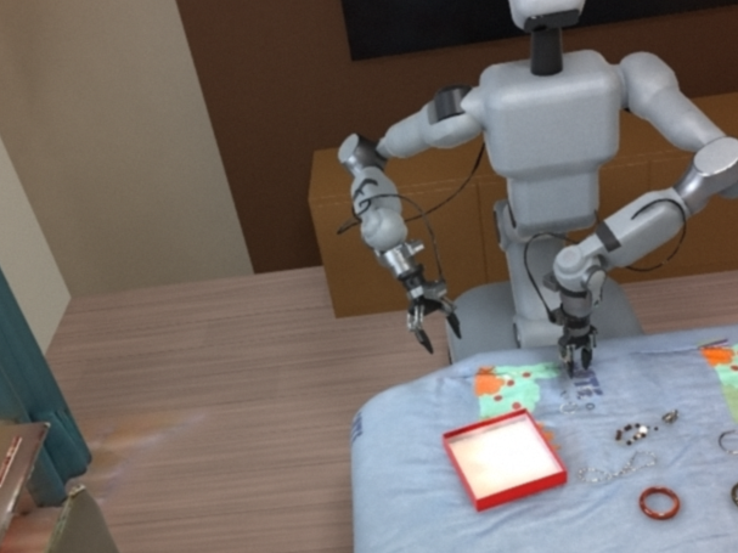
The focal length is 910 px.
Q: Report the depth value at the reddish-brown bangle at (647, 494).
[A] 1.84 m [B] 2.69 m
A: [A]
Q: Report the depth value at the red open box at (501, 462).
[A] 1.11 m [B] 3.52 m [C] 1.98 m [D] 0.63 m
A: [C]
Q: Report the depth value at the surface at (613, 20).
[A] 1.73 m [B] 3.01 m
A: [B]
